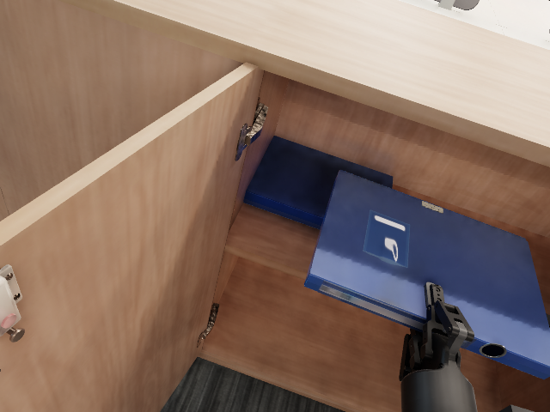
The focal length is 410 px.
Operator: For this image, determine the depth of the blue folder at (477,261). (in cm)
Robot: It's about 58.8 centimetres away.
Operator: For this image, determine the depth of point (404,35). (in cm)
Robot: About 64.9 centimetres.
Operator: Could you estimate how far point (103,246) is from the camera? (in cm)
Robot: Looks like 36.7 centimetres.
